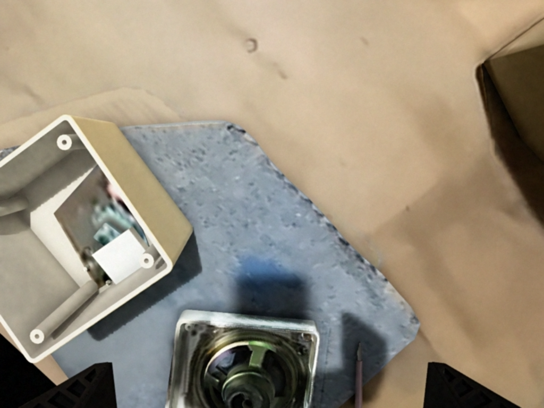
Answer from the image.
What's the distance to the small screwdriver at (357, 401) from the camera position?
The depth is 29.1 centimetres.

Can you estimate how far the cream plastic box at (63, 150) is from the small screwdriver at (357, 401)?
They're about 26.6 centimetres apart.

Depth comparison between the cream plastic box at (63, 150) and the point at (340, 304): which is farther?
The point at (340, 304), by depth.

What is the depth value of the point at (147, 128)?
I'd say 25.5 centimetres.

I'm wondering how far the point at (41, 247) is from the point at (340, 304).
Approximately 20.7 centimetres.

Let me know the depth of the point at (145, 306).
Somewhere near 27.8 centimetres.

